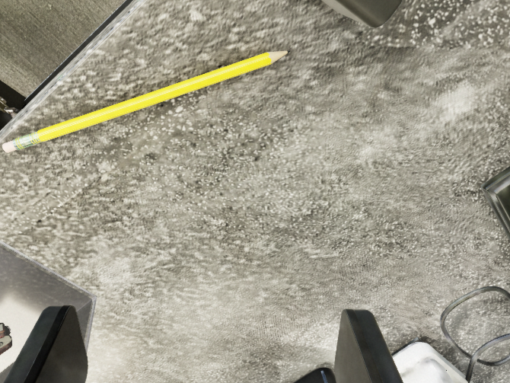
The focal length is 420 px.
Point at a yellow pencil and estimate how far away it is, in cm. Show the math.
Location: (83, 119)
Edges: (3, 149), (289, 51)
Apparent size = sqrt((289 - 3)^2 + (149 - 51)^2) = 302 px
Physical size: about 18.8 cm
Depth = focal length * physical size / apparent size = 420 * 18.8 / 302 = 26.1 cm
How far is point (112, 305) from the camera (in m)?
0.347
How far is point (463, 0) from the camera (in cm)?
26.6
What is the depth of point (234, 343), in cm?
39.3
